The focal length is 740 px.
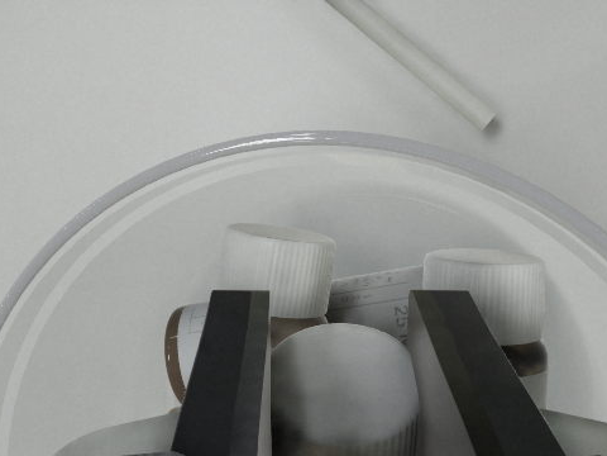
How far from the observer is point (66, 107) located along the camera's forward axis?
7.11 inches

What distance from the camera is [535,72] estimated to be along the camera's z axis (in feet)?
0.53

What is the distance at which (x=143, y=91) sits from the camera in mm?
177

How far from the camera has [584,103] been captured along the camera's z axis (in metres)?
0.16

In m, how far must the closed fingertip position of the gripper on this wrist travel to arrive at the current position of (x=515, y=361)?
0.04

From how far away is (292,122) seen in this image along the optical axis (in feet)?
0.56

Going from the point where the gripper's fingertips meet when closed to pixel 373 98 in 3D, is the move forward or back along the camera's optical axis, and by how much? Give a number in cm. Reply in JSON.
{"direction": "forward", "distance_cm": 7.2}

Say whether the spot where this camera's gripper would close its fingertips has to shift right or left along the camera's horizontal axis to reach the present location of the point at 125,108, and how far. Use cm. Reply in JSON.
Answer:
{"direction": "left", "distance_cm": 4.8}

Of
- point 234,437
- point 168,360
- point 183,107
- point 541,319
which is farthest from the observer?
point 183,107

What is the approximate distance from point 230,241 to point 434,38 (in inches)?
2.76

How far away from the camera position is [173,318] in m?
0.16

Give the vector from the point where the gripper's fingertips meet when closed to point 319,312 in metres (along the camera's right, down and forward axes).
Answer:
(-0.002, -0.002, 0.037)

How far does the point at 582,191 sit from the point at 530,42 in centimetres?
3.5

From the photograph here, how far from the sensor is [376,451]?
0.08 meters

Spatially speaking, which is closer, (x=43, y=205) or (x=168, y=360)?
(x=168, y=360)

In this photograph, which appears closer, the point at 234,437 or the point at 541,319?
the point at 234,437

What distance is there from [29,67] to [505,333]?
0.13 metres

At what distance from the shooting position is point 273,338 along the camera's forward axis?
0.13 meters

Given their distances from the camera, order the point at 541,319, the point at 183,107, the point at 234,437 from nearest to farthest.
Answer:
the point at 234,437 → the point at 541,319 → the point at 183,107

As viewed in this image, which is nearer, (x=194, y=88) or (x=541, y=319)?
(x=541, y=319)

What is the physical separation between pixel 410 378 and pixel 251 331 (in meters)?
0.02

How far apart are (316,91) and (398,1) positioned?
2.7cm

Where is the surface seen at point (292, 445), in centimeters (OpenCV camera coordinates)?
(-0.1, 2.5, 8.6)

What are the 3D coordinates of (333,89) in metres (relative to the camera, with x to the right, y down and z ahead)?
(0.007, -0.032, 0.170)

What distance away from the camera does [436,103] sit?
0.546 feet

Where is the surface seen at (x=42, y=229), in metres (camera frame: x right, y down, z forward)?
(-0.066, 0.000, 0.185)
